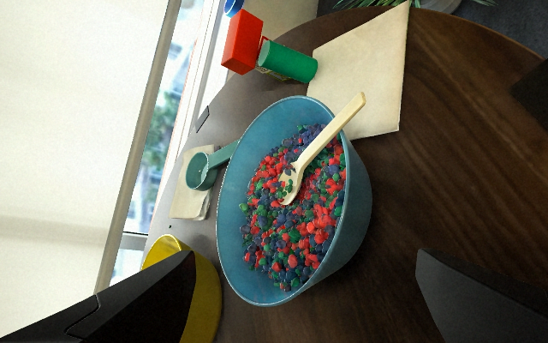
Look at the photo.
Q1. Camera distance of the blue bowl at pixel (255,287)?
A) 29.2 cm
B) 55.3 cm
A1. A)

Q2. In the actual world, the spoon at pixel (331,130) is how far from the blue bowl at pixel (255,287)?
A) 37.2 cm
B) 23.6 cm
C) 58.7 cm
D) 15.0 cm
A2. D)

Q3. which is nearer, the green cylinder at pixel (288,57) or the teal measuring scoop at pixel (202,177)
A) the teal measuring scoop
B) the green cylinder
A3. B)

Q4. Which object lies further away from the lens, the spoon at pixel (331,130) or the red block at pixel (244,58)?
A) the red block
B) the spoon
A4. A)

